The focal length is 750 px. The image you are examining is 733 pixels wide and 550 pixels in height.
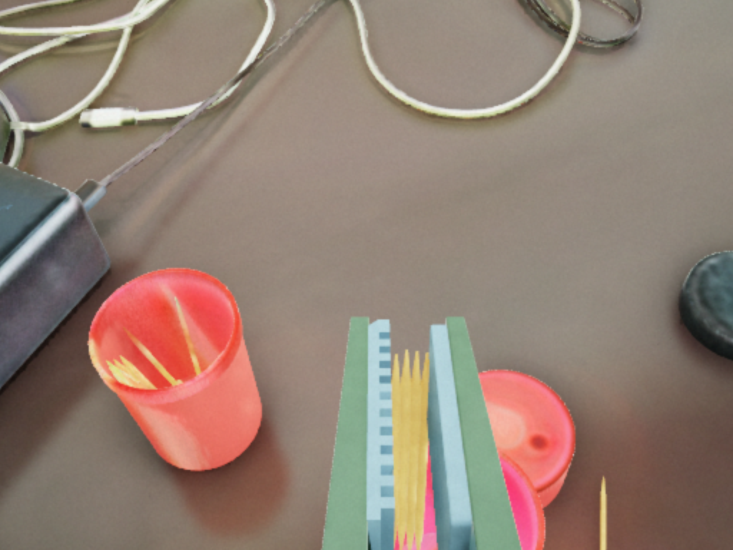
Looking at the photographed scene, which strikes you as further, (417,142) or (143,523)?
(417,142)

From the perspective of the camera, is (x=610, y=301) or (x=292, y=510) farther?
(x=610, y=301)

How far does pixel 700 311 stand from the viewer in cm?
31.4

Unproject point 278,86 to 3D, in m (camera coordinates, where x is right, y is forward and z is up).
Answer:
(-0.051, 0.436, 0.109)

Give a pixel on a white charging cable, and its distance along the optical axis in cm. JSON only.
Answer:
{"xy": [554, 69], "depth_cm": 42.0}

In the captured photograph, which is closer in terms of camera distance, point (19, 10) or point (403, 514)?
point (403, 514)

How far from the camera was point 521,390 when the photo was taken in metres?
0.284

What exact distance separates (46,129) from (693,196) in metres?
0.346

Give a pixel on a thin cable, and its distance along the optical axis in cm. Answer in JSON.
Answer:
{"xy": [88, 189], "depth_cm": 34.7}

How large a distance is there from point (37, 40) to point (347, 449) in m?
0.446

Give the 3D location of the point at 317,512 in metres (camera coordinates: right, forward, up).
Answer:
(-0.019, 0.282, -0.089)

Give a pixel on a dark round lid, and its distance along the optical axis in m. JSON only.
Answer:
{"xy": [730, 292], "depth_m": 0.319}

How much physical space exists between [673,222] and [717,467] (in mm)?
125

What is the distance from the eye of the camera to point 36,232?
306 mm

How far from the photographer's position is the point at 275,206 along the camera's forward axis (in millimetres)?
378

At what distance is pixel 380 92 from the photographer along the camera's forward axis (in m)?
0.429

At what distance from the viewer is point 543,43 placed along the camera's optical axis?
0.450m

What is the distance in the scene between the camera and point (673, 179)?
37.8 centimetres

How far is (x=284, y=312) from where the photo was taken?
0.338 meters

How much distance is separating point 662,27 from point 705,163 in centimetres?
11.8
